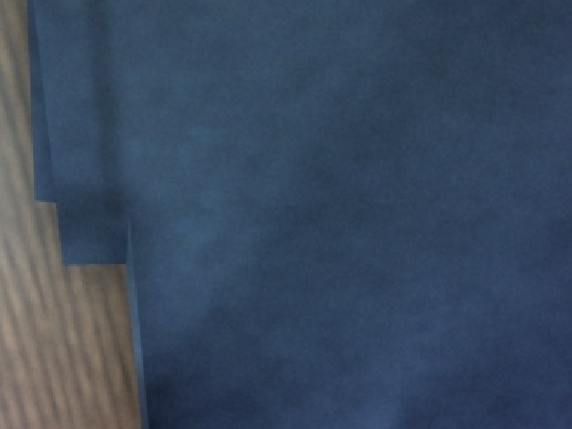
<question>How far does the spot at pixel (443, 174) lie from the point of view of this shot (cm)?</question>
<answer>8.3 centimeters</answer>
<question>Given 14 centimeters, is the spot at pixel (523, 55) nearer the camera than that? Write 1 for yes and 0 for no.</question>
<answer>1</answer>
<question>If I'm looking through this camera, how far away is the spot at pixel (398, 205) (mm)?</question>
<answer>84 millimeters</answer>
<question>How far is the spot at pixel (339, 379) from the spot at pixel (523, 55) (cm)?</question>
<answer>4.0 centimeters</answer>
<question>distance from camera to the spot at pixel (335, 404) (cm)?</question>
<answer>9.5 centimeters</answer>
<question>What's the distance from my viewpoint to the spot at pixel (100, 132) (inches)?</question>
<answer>3.1 inches</answer>
